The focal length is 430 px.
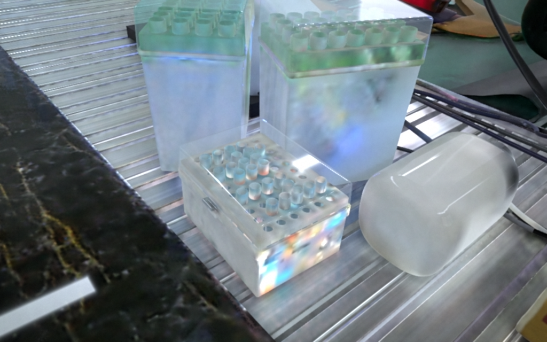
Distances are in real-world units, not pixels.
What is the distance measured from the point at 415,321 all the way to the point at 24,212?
32.7cm

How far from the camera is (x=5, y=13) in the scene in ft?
2.696

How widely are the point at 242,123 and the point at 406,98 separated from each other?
15.0 cm

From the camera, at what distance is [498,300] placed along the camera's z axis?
331 mm

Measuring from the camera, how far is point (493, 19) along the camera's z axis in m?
0.254

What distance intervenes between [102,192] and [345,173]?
0.228 metres

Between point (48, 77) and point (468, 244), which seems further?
point (48, 77)

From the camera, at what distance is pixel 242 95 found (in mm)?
377

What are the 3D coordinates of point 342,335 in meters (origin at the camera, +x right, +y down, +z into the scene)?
(0.046, 0.110, 0.290)

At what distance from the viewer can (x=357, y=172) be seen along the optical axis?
423mm

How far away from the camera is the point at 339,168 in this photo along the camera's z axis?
0.411m

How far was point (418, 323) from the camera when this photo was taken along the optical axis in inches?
11.81

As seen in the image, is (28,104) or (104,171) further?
(28,104)

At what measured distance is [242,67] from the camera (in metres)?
0.362

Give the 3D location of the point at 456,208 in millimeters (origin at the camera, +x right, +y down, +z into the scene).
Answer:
(123, 25, 292)

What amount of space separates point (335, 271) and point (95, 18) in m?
0.715

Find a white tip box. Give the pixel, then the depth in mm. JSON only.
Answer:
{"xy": [302, 199], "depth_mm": 294}

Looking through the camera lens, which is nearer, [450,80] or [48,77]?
[48,77]
